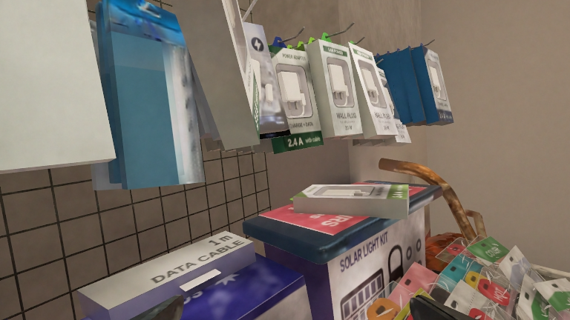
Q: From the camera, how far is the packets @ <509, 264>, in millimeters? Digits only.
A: 412
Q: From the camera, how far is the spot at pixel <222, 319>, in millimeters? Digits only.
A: 263
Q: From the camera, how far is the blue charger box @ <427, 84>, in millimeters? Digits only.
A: 635
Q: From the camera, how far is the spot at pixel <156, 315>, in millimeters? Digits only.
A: 79
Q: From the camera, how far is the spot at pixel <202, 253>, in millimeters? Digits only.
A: 341
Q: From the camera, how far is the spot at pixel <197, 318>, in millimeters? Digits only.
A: 268
